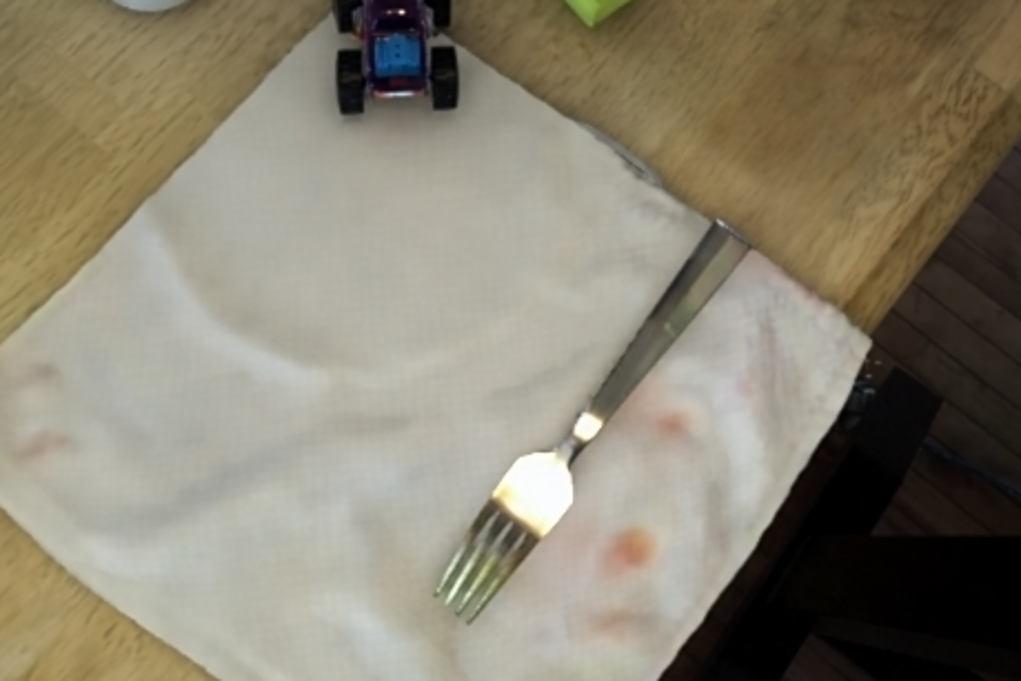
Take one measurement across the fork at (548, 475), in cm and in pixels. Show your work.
True size ≈ 19.9 cm
Edges: (445, 605), (739, 237)
Size in pixels = √((739 - 445)² + (605 - 237)²) = 471 px
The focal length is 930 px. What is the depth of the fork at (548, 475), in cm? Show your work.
Distance from the camera = focal length · true size / size in pixels = 930 · 19.9 / 471 = 39.3 cm
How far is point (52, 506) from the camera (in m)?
0.37
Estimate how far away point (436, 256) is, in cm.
39.8
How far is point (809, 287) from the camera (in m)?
0.40
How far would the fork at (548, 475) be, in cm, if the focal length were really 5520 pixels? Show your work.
Distance from the camera = focal length · true size / size in pixels = 5520 · 19.9 / 471 = 233.2 cm
